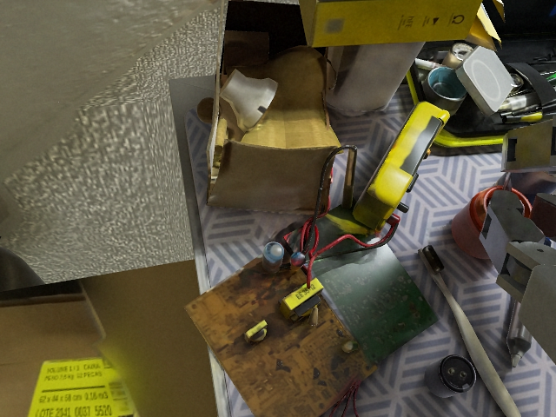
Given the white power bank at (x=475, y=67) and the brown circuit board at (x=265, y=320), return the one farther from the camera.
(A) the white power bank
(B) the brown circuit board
A
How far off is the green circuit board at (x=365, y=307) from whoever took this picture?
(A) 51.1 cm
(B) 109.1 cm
A
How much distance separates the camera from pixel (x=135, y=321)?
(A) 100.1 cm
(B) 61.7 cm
B
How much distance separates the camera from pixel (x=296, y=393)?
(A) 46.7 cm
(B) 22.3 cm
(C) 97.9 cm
A
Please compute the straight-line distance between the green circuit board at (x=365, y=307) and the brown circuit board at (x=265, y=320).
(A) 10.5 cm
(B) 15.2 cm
A
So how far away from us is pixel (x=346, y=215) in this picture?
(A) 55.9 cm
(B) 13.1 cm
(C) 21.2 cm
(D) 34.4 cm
A
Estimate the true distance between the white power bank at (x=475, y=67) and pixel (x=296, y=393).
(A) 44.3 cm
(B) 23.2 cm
A
